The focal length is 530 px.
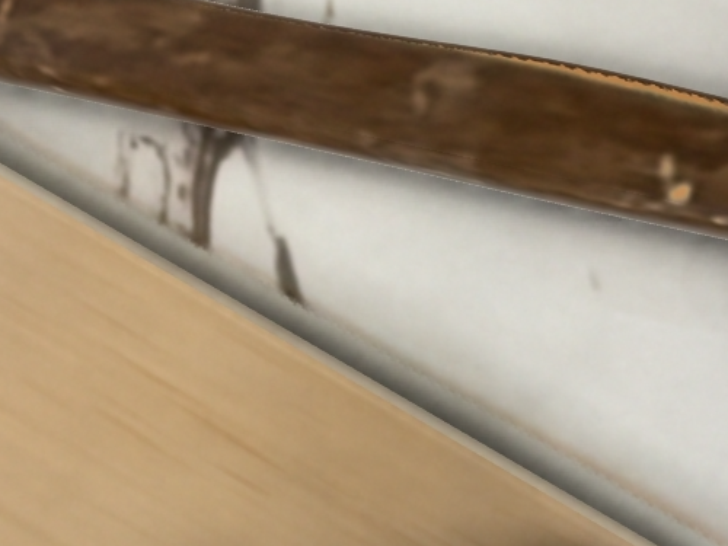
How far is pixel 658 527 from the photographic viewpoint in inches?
5.54

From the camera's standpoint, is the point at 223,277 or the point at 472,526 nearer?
the point at 472,526

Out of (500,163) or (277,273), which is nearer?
(500,163)

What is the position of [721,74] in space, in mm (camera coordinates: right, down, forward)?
(102, -57, 145)

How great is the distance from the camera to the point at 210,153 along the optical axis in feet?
0.51

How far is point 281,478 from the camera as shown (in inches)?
5.19

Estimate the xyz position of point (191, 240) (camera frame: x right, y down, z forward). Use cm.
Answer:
(-4.9, -0.9, 15.5)

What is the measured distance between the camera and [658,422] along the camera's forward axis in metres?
0.14

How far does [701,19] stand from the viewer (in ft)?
0.48

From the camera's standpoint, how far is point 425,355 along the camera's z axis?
14.8cm

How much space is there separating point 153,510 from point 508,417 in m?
0.09

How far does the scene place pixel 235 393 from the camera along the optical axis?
0.13 metres

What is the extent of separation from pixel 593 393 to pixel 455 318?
0.141 feet

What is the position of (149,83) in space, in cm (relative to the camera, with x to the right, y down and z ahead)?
(-5.3, -4.7, 13.6)

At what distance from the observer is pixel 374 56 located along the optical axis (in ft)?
0.43

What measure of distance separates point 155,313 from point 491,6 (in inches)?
4.94

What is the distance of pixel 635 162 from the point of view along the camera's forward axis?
0.403 ft

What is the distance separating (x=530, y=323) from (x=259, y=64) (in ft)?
0.32

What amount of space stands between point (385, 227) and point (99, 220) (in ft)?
0.27

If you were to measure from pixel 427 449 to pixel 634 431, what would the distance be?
60 mm
